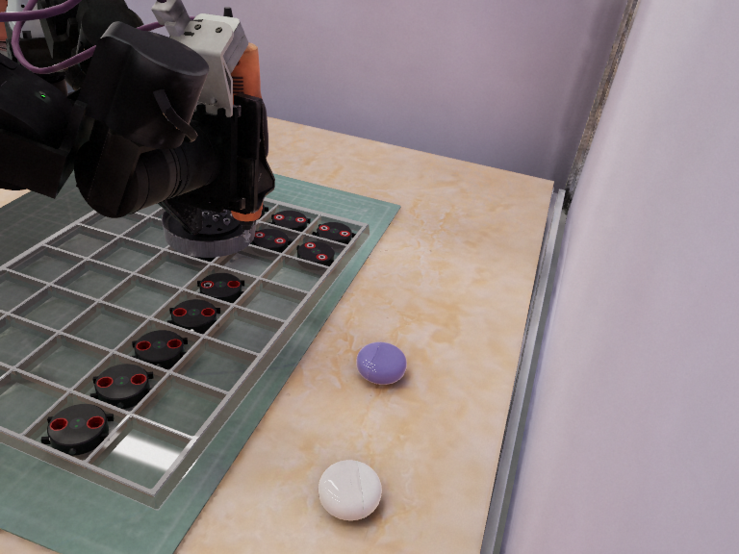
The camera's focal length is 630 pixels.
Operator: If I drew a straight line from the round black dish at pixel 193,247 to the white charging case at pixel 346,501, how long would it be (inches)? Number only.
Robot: 14.2
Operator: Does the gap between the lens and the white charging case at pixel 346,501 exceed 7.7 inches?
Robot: Yes
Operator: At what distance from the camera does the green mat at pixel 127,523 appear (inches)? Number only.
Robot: 18.4
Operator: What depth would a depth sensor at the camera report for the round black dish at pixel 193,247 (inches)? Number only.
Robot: 28.2
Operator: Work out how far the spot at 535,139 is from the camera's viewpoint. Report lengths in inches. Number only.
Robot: 42.6
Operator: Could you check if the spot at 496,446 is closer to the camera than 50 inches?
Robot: Yes
